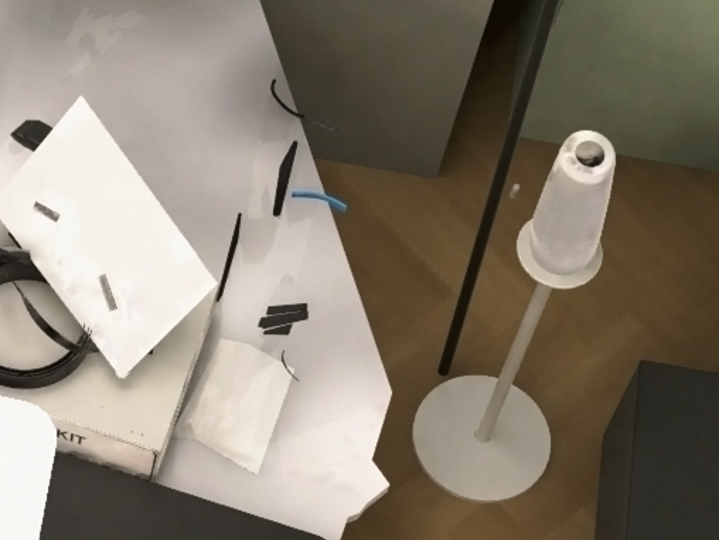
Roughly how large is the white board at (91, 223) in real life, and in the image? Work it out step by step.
True size: about 34.5 cm
Edges: (35, 150), (171, 328)
Apparent size = sqrt((171 - 35)^2 + (328 - 150)^2) = 224 px
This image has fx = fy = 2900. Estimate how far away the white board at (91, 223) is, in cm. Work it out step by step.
Depth = focal length * true size / apparent size = 2900 * 34.5 / 224 = 446.7 cm
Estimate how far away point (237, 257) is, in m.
4.710
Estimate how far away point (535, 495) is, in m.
5.363
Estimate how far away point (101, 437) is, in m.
4.422
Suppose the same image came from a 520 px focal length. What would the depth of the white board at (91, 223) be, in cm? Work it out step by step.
Depth = focal length * true size / apparent size = 520 * 34.5 / 224 = 80.1 cm
